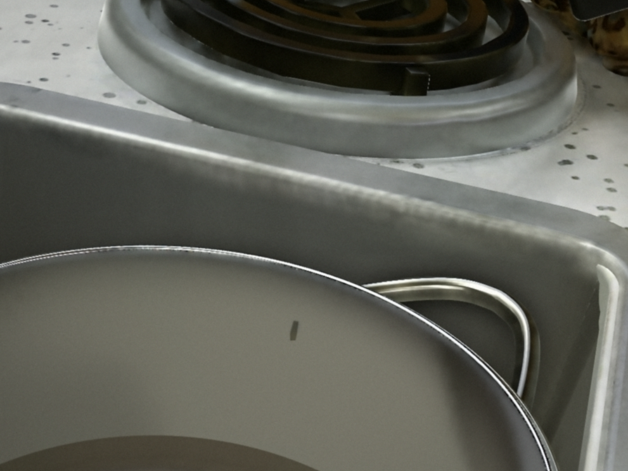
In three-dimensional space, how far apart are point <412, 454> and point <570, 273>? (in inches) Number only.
2.1
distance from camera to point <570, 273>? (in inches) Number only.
10.8
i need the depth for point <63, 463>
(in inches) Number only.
10.8
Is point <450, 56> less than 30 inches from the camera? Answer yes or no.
Yes.
